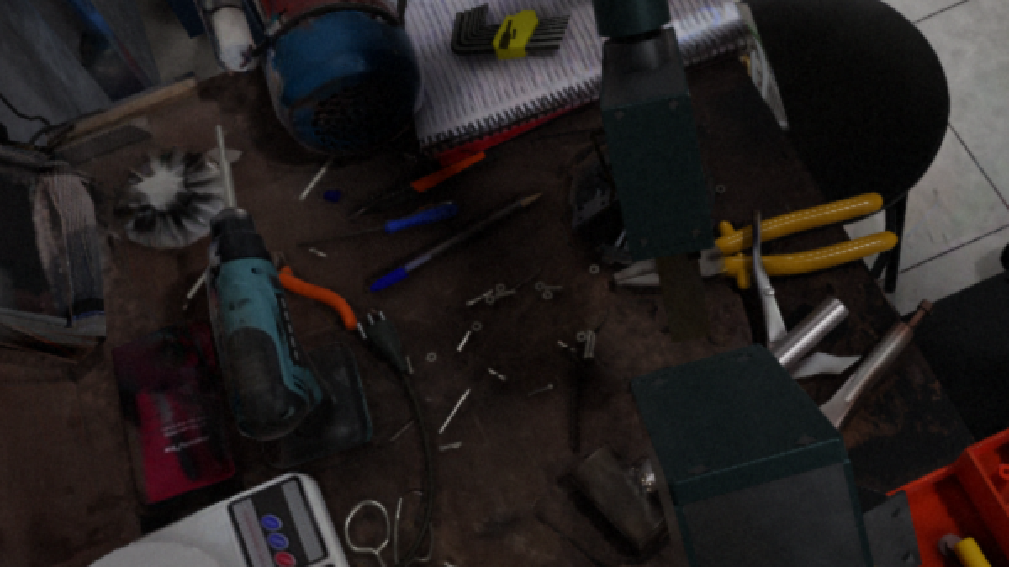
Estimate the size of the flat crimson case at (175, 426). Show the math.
Real size: about 13.5 cm
Edges: (157, 330), (189, 496)
Apparent size = sqrt((189 - 157)^2 + (496 - 330)^2) = 169 px
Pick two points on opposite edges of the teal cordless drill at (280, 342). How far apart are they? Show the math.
Real size: about 23.9 cm
Edges: (215, 134), (316, 457)
Apparent size = sqrt((316 - 215)^2 + (457 - 134)^2) = 338 px
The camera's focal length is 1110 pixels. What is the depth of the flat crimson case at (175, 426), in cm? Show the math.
Depth = focal length * real size / apparent size = 1110 * 13.5 / 169 = 88.7 cm
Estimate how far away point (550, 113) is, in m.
0.900
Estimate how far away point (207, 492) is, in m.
0.822
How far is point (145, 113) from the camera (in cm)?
97.9
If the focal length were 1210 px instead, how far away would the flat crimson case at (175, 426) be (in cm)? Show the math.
Depth = focal length * real size / apparent size = 1210 * 13.5 / 169 = 96.7 cm
